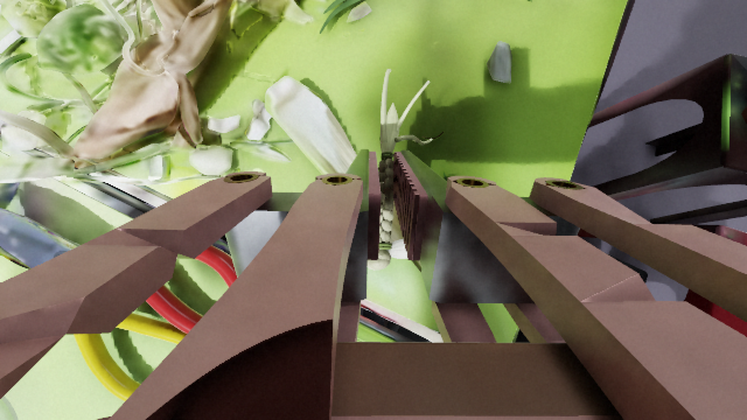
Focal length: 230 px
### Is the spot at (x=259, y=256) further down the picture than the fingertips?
yes

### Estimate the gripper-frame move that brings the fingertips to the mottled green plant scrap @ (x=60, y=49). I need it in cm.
22.7 left, 6.5 up and 9.4 forward

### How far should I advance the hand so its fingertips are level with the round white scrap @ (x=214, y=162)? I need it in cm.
6.7

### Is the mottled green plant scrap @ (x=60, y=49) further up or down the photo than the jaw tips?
up

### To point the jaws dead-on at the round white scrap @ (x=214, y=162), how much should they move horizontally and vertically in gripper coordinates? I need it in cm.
12.2 left and 1.0 down

